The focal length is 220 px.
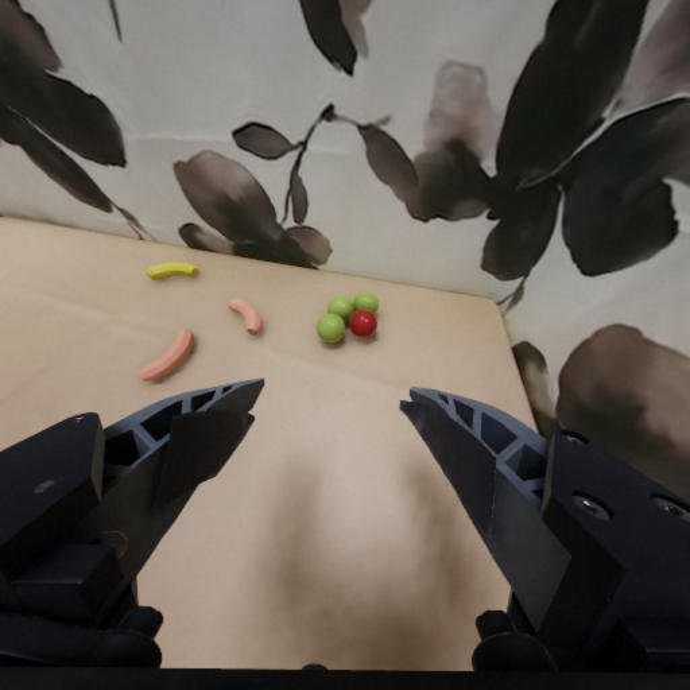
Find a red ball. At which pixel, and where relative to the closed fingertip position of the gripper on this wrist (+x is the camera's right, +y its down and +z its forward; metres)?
[368, 321], offset (0.033, -0.055, 0.134)

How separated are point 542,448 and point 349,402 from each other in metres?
0.176

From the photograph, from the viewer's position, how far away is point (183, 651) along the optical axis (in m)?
0.133

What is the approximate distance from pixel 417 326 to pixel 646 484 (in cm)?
25.8

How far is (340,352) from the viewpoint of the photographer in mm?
266

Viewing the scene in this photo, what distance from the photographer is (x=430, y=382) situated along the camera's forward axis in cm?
24.8

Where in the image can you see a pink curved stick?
(255, 328)

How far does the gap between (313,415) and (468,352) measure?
7.90 inches

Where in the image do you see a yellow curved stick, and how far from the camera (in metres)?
[183,268], 0.323 metres

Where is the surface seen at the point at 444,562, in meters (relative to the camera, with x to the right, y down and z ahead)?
(0.071, 0.157, 0.161)

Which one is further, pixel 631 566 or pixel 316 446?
pixel 316 446

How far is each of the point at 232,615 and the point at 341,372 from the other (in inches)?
7.48

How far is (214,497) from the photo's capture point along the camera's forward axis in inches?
6.97

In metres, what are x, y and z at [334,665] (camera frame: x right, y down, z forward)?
(-0.006, 0.190, 0.132)

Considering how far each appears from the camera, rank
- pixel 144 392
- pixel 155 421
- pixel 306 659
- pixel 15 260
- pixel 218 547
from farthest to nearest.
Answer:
1. pixel 15 260
2. pixel 144 392
3. pixel 218 547
4. pixel 306 659
5. pixel 155 421

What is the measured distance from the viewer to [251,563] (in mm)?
156

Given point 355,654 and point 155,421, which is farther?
point 355,654

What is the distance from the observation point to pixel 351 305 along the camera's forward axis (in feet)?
0.897

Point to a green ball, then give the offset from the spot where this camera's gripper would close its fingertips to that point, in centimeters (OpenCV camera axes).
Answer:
(326, 322), offset (-1.5, -5.3, 12.8)

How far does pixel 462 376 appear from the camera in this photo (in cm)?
25.4

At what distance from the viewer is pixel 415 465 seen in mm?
197
